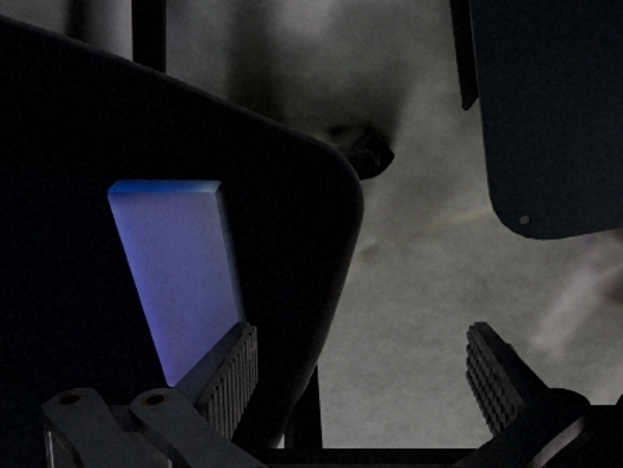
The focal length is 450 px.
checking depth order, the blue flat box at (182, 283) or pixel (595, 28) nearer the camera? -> The blue flat box at (182, 283), I think.
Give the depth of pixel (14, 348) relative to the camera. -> That's 33.8 cm.
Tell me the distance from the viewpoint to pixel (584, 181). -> Somewhere near 45.2 cm.
